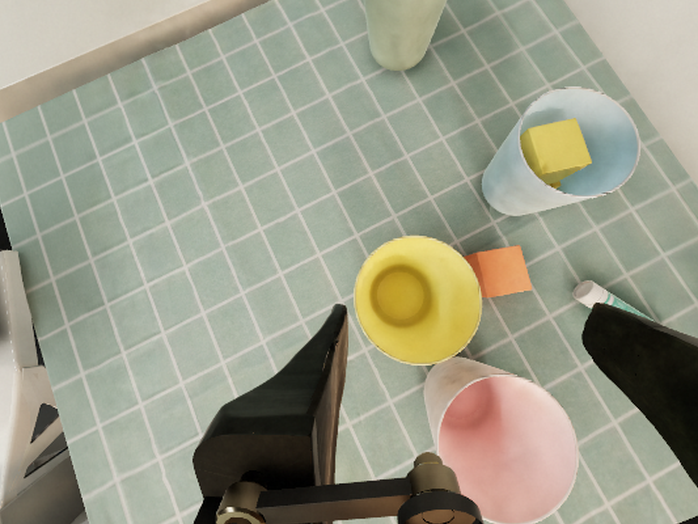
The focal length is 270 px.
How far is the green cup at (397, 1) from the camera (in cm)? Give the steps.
True size ≈ 6.4 cm
Edges: (364, 1), (446, 1)
Apparent size = 446 − 364 = 82 px
Depth = focal length × true size / apparent size = 270 × 6.4 / 82 = 21.1 cm
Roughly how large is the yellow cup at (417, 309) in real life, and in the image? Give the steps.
True size ≈ 7.6 cm
Edges: (417, 235), (417, 365)
Apparent size = 365 − 235 = 130 px
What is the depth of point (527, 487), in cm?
16.0
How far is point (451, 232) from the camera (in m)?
0.250
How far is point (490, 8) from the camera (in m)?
0.285
